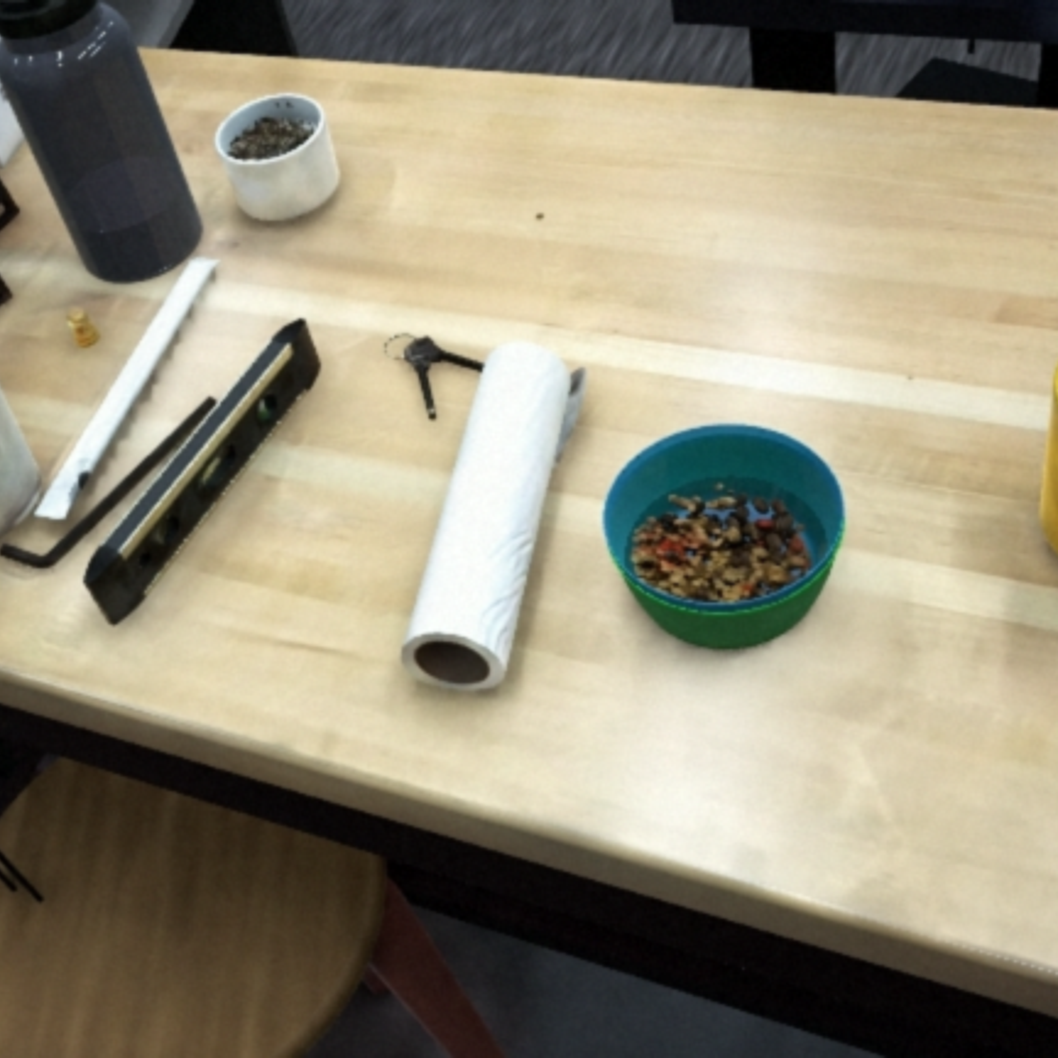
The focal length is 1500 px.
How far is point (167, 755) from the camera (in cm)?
87.6
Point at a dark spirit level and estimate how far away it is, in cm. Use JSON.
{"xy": [275, 375], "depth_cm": 91.8}
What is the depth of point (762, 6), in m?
1.284
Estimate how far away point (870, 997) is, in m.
0.739
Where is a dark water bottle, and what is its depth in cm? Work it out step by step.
Position in the image: (121, 140)
Edges: (55, 32), (150, 278)
Apparent size = sqrt((150 - 55)**2 + (278 - 32)**2) = 264 px
Real size ~ 18.2 cm
Distance from the camera = focal length * real size / apparent size = 1500 * 18.2 / 264 = 103.4 cm
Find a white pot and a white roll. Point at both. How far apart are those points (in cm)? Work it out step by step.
White pot: pixel (314, 172), depth ~ 105.0 cm
White roll: pixel (527, 439), depth ~ 82.1 cm
Offset in the image plane ~ 24.1 cm
Depth offset = 105.0 - 82.1 = 22.9 cm
Straight-line distance = sqrt(offset in the image plane**2 + depth offset**2) = sqrt(24.1**2 + 22.9**2) = 33.2 cm
